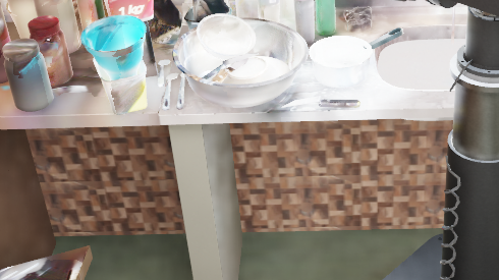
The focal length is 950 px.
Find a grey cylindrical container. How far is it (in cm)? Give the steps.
Pixel: (34, 87)
Edges: (18, 38), (36, 110)
Size in pixels = sqrt((36 - 18)**2 + (110 - 38)**2) = 74 px
Physical size ~ 19.0 cm
Distance from the camera = focal length * physical size / size in pixels = 950 * 19.0 / 74 = 243.9 cm
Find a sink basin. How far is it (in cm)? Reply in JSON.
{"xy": [445, 34], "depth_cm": 278.4}
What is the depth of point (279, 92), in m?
2.44
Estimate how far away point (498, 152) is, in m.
2.10
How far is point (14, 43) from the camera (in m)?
2.42
